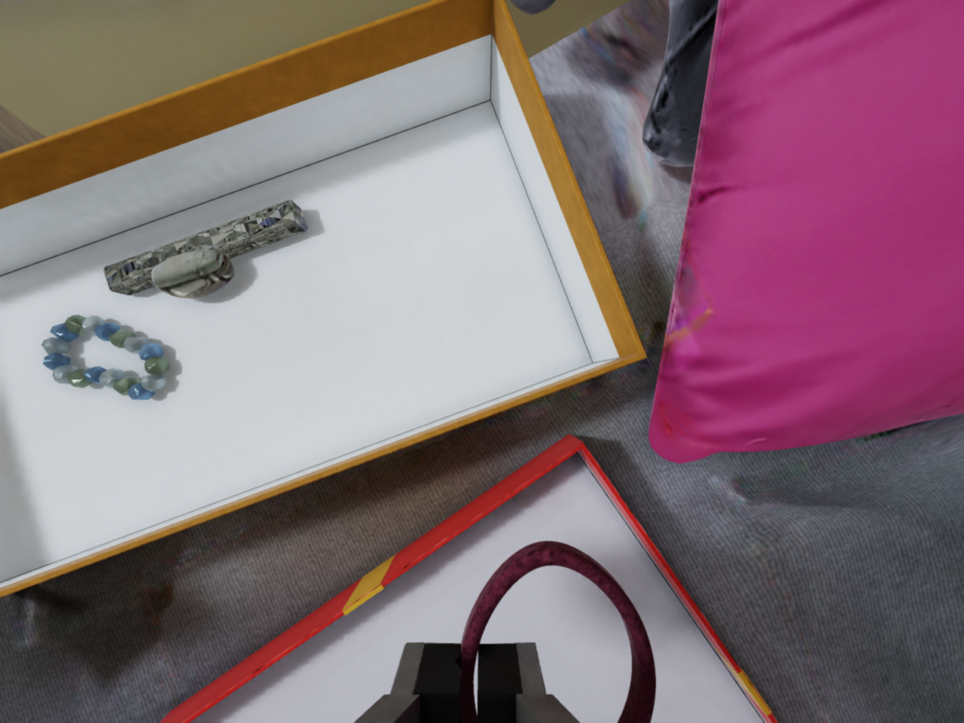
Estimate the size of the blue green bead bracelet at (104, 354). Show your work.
Real span ≈ 6.8 cm
Endpoints: (42, 341), (169, 369)
Span in pixels = √((169 − 42)² + (369 − 341)²) = 130 px
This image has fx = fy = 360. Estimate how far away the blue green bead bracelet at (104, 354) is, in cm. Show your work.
Depth = focal length × real span / span in pixels = 360 × 6.8 / 130 = 18.8 cm
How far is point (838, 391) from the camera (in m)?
0.151
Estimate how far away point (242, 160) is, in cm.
19.4
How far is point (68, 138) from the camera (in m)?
0.152
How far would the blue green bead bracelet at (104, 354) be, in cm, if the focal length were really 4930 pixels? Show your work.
Depth = focal length × real span / span in pixels = 4930 × 6.8 / 130 = 257.9 cm
